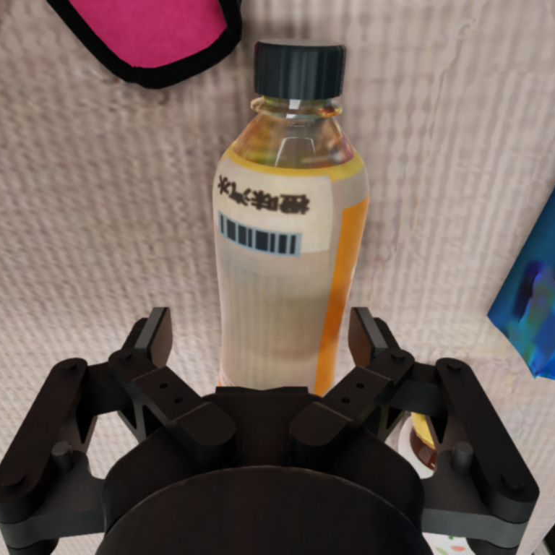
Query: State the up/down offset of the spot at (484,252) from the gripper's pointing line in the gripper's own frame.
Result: Up by 24 mm
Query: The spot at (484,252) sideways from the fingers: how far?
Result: Right by 119 mm
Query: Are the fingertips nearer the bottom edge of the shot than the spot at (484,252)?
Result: Yes
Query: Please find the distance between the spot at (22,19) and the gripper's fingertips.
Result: Roughly 159 mm
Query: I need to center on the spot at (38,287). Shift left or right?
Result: Left
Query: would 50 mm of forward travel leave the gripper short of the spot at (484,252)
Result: No
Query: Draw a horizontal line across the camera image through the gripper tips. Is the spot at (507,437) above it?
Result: No
